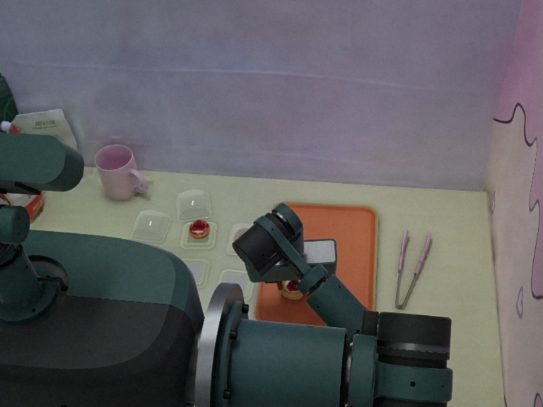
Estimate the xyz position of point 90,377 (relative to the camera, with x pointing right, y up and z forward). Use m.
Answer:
(-0.165, -0.158, 0.669)

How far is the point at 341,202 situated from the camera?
153.0 centimetres

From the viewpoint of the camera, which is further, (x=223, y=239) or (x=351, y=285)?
(x=223, y=239)

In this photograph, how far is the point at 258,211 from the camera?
5.019ft

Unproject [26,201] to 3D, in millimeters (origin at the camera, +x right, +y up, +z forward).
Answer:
(-500, 4, 1505)

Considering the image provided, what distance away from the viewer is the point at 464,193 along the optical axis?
1521mm

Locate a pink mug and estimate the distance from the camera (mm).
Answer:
(117, 178), 1527 mm

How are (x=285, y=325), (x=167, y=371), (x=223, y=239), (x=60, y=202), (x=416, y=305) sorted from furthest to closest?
1. (x=60, y=202)
2. (x=223, y=239)
3. (x=416, y=305)
4. (x=285, y=325)
5. (x=167, y=371)

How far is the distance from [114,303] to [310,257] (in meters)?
0.552

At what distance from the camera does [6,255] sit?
0.665 m

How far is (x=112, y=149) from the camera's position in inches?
61.74

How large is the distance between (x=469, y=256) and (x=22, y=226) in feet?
3.214

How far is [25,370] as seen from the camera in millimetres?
674

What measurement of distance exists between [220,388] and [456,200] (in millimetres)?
929

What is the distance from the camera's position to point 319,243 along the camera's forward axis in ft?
4.031

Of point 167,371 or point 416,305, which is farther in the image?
point 416,305

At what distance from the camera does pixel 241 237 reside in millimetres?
1072

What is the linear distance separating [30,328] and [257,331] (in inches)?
8.63

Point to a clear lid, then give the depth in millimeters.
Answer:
(194,198), 1521 millimeters
